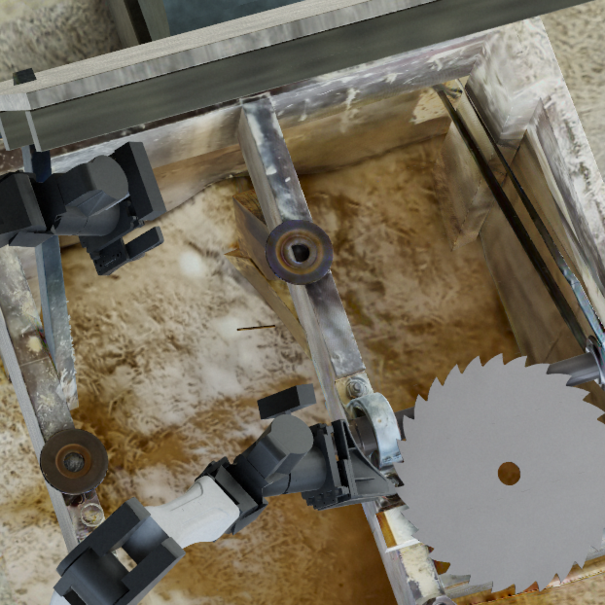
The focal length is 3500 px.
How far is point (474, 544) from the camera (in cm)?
440.8
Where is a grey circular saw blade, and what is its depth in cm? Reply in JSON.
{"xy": [550, 434], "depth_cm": 445.3}
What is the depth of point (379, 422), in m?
4.398
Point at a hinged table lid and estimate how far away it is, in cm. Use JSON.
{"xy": [194, 69], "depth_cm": 361.0}
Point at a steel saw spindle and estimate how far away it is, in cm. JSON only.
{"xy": [591, 358], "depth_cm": 448.1}
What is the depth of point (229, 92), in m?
3.621
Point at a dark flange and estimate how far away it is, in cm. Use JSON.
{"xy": [51, 463], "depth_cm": 440.0}
